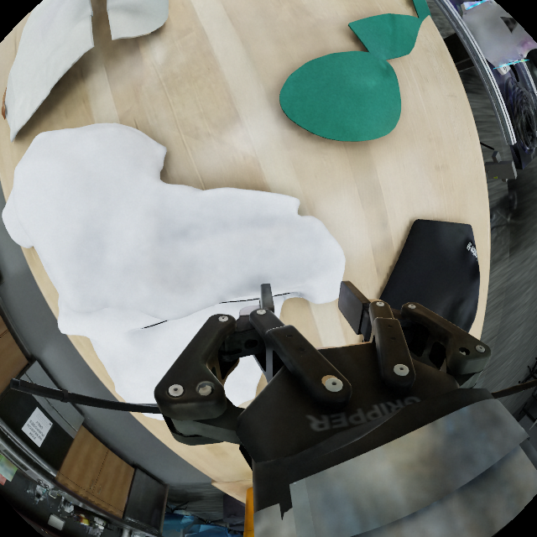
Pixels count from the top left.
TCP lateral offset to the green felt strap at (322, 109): 22 mm right
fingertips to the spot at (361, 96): 181 mm
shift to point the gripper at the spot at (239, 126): 47 mm left, 128 mm up
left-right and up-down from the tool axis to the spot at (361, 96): 61 mm right, 163 mm up
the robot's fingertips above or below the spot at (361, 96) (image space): below
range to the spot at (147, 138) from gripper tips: 177 mm
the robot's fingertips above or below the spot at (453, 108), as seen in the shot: below
